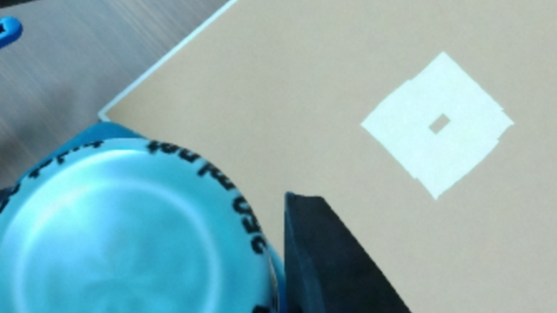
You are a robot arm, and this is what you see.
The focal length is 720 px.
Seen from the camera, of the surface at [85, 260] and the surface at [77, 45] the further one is the surface at [77, 45].
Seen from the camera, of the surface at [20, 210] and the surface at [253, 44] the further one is the surface at [253, 44].
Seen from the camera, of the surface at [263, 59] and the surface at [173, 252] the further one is the surface at [263, 59].
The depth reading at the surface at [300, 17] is 0.277 m.
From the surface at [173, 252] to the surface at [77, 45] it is 0.334 m.
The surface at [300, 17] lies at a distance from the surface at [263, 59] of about 0.022 m.
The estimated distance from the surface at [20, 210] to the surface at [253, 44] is 0.208 m.
